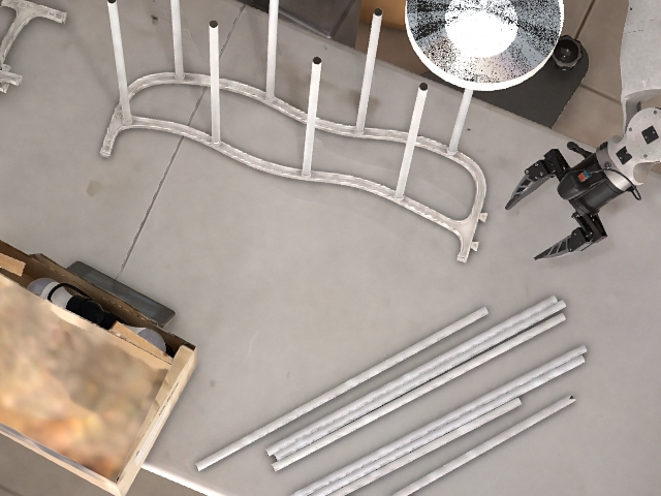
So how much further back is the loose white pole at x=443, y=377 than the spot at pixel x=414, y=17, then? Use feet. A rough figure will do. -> 6
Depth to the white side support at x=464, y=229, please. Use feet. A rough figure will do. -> 12
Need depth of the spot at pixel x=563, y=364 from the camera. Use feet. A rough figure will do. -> 12
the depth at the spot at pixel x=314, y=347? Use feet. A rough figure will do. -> 12
